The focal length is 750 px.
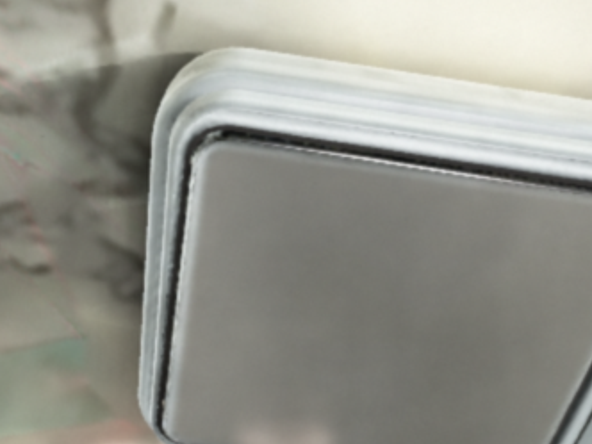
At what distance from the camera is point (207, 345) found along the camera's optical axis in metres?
0.099

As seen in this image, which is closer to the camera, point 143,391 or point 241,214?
point 241,214

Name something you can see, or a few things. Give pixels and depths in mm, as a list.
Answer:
- silver digital scale (591, 323): 98 mm

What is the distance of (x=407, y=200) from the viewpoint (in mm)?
88

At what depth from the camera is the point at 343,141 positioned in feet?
0.280

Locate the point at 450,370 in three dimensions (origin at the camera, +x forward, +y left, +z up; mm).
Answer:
(102, -21, -20)

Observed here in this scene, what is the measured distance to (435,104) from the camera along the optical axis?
0.087 m

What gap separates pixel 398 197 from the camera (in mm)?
88

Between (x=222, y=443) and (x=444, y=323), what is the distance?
38 millimetres

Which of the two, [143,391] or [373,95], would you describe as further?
[143,391]

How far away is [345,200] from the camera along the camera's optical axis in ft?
0.290

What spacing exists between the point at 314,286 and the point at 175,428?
3.2cm

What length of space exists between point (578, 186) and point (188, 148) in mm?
46

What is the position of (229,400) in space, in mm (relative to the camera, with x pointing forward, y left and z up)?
(105, 10, -25)

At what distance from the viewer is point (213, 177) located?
0.086 metres

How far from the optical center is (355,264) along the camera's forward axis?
0.093 m
